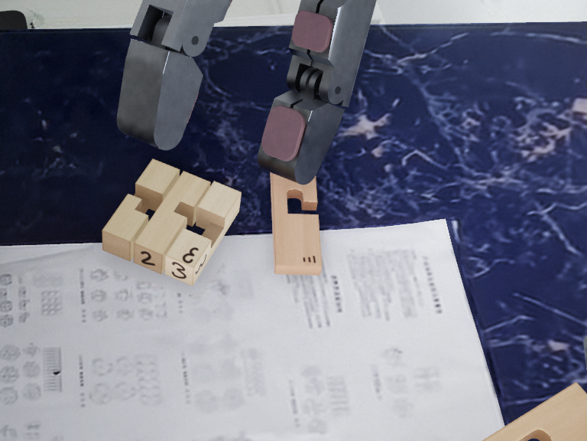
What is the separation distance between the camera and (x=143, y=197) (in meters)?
0.769

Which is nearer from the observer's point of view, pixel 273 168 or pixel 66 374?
pixel 66 374

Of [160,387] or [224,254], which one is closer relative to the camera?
[160,387]

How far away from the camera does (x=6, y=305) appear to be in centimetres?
72.1

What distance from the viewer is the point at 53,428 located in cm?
67.6

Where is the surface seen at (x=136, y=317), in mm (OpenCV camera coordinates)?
(-91, 56, 726)

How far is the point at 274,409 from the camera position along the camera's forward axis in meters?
0.699

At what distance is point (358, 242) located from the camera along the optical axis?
77.7 centimetres

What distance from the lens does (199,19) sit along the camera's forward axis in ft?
2.183

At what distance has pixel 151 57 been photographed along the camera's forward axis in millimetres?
667

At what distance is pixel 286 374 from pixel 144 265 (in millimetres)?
108

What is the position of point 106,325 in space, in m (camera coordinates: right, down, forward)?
(-0.107, 0.060, 0.721)

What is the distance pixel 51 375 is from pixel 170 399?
0.220ft

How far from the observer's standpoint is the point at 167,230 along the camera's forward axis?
0.743m

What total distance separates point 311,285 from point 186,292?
7.5 centimetres

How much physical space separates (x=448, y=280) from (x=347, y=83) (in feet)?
0.439
